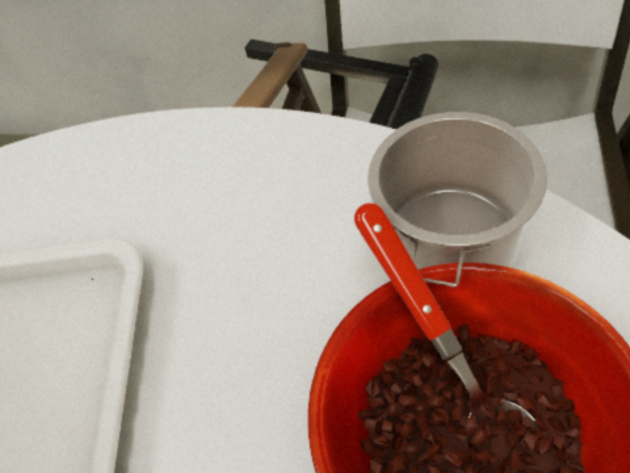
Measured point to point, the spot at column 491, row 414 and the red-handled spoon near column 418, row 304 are 7.1 centimetres apart.
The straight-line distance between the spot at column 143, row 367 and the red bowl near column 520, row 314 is 23.8 centimetres.
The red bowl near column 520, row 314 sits 31.0 centimetres from the camera.
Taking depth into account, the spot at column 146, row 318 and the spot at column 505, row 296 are 23.8 centimetres apart.
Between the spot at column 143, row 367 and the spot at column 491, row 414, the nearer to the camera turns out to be the spot at column 491, row 414.
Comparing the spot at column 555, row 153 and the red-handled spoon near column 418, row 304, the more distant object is the spot at column 555, row 153.
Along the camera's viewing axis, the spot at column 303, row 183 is 43.2 centimetres out.
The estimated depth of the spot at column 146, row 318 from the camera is 38.8 centimetres.
